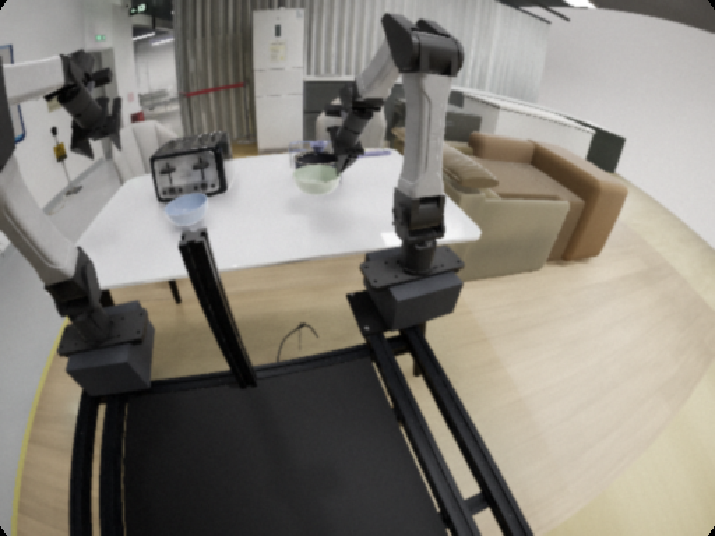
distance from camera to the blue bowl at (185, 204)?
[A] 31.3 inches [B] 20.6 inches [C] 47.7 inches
A
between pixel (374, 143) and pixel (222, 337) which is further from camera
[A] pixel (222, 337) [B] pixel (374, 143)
B
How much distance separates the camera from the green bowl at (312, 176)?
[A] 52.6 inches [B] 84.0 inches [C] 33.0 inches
C
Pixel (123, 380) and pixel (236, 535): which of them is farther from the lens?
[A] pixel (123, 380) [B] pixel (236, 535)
A
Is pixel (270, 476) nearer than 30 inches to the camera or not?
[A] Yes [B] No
A
